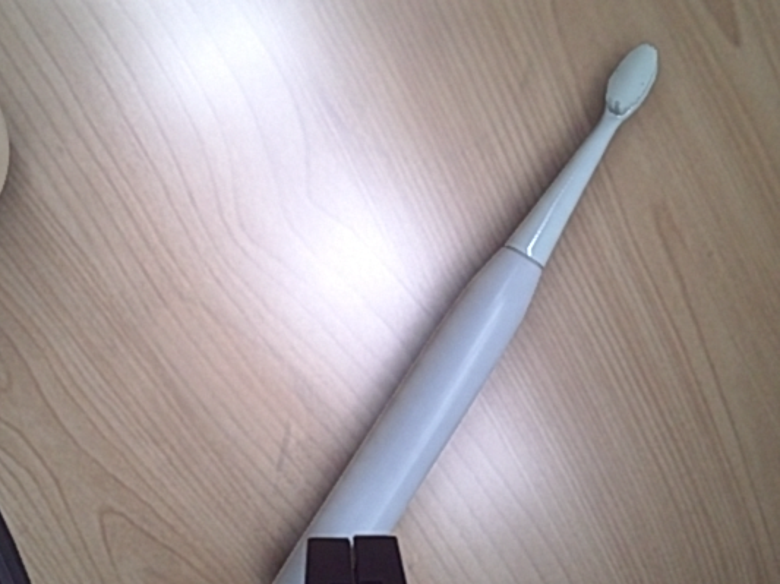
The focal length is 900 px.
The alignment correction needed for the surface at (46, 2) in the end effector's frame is 9 centimeters to the left and 10 centimeters up.
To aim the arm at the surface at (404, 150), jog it 2 centimeters to the right and 6 centimeters up.
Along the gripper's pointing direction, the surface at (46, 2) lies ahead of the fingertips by 13 centimeters.
